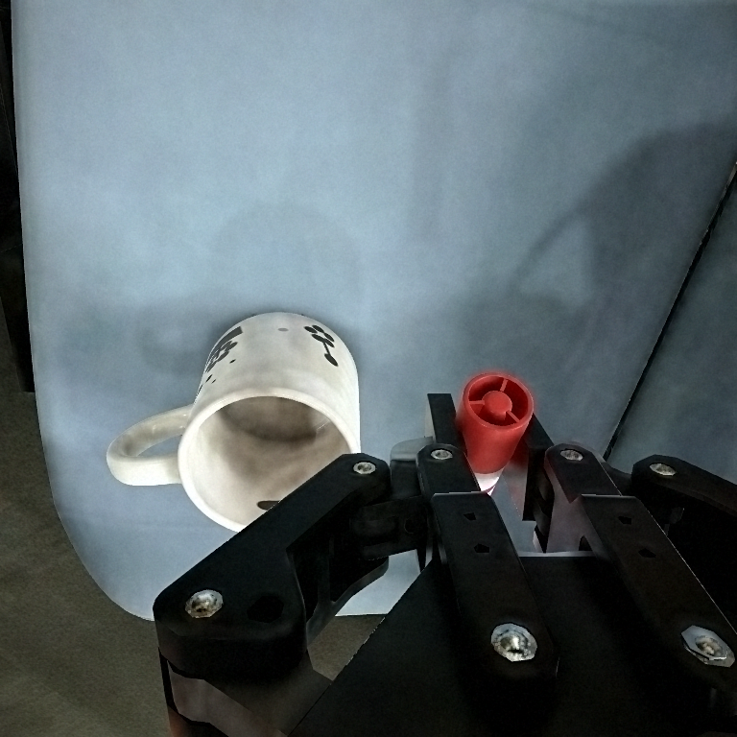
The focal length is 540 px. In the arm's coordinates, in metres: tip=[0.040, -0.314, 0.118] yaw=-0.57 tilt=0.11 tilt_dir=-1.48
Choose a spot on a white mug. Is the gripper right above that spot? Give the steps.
White mug: at (273, 369)
Where the gripper would land: (405, 274)
Gap right in the picture ≈ -0.074 m
Gap up in the picture ≈ -0.024 m
Picture right, in the arm's axes = (cos(yaw), sin(yaw)) = (cos(-0.57), sin(-0.57)) = (0.842, -0.540)
Picture up, in the arm's axes = (-sin(yaw), cos(yaw)) = (0.540, 0.842)
Move = gap right × picture right + gap up × picture up = -0.074 × (0.842, -0.540) + (-0.024) × (0.540, 0.842) = (-0.075, 0.020) m
Target = tip + move = (0.040, -0.314) + (-0.075, 0.020) = (-0.035, -0.294) m
Length of the move = √((-0.075)² + 0.020²) = 0.078 m
Lined up (within 0.02 m)? 0.078 ≥ 0.02, so no
